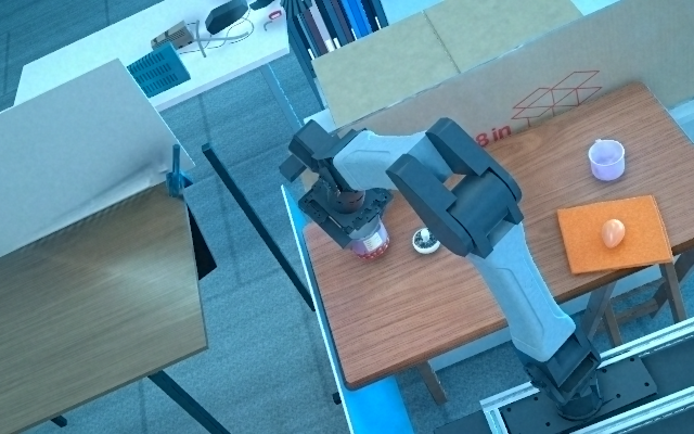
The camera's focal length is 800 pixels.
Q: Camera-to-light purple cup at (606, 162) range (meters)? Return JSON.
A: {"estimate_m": 1.28}
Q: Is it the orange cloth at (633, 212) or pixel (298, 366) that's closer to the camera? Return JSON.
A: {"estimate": "orange cloth at (633, 212)"}
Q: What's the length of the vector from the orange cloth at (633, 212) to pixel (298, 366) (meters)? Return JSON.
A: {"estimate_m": 1.11}
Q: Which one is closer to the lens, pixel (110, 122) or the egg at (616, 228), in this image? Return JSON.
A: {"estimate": "egg at (616, 228)"}
